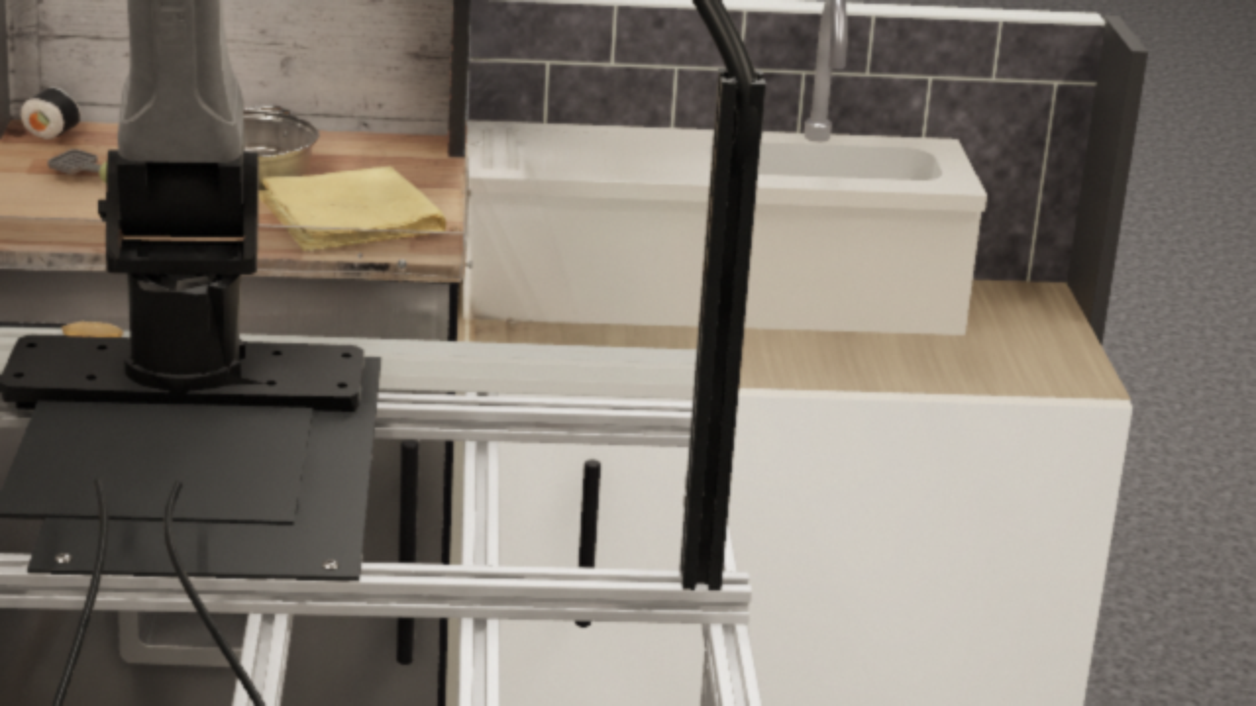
The sushi roll width?
0.04 m
